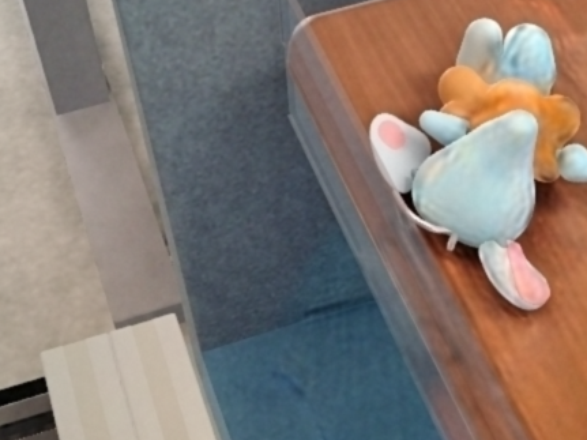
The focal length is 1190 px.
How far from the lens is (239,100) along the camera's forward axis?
502mm

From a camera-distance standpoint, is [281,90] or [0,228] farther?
[0,228]

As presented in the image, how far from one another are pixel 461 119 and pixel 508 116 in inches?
0.98

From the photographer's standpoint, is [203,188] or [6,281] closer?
[203,188]

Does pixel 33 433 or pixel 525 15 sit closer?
pixel 33 433

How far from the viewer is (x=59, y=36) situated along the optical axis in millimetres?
1228

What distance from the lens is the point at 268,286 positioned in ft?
1.855

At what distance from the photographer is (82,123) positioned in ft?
4.255

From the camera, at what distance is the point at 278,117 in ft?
1.684

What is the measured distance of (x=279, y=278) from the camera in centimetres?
56.5

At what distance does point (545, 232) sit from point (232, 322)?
0.724ft

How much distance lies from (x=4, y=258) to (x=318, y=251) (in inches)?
28.90

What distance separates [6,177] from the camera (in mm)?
1300

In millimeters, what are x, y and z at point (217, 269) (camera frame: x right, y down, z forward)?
(-35, 23, 549)

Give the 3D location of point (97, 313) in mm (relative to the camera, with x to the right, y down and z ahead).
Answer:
(-193, 92, 1178)

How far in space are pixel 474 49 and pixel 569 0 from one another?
0.236ft

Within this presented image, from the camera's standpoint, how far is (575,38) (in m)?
0.444
